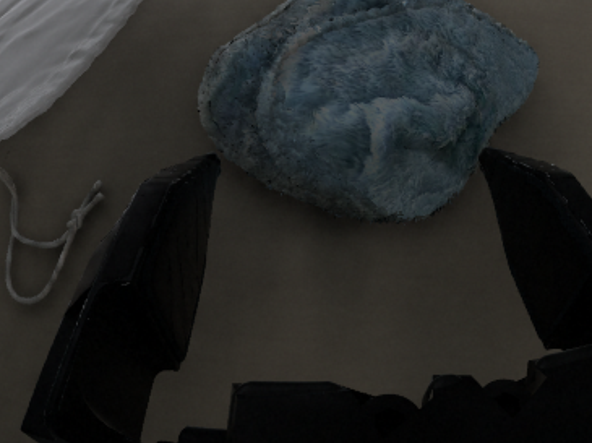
The blue towel at (394,73) sits 17cm from the camera.
The depth of the spot at (75,192) is 20cm.
The camera's distance to the spot at (360,343) comes out to 16cm.
Of the spot at (214,211) and the spot at (484,98), the one in front from the camera's view is the spot at (484,98).
The depth at the spot at (163,59) is 23cm.
The camera's distance to the spot at (524,242) comes out to 8cm.
The spot at (388,185) sits 15cm from the camera.
